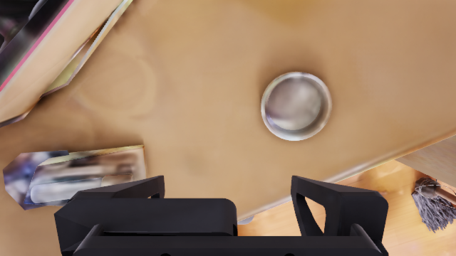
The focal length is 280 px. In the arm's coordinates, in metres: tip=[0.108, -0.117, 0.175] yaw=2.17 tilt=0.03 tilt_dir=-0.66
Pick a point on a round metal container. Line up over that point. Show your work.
Round metal container: pixel (292, 110)
Going straight down, the gripper lands at: (231, 121)
Gap right in the image ≈ 0.074 m
Gap up in the image ≈ 0.016 m
Image right, in the arm's axes = (cos(yaw), sin(yaw)) = (cos(2.17), sin(2.17)) = (-0.564, 0.826)
Image up, in the arm's axes = (-sin(yaw), cos(yaw)) = (-0.826, -0.564)
Move = gap right × image right + gap up × image up = 0.074 × (-0.564, 0.826) + 0.016 × (-0.826, -0.564) = (-0.055, 0.052) m
Goal = tip + move = (0.108, -0.117) + (-0.055, 0.052) = (0.053, -0.065) m
Length of the move = √((-0.055)² + 0.052²) = 0.076 m
Lined up before moving (within 0.02 m)? 0.076 ≥ 0.02, so no
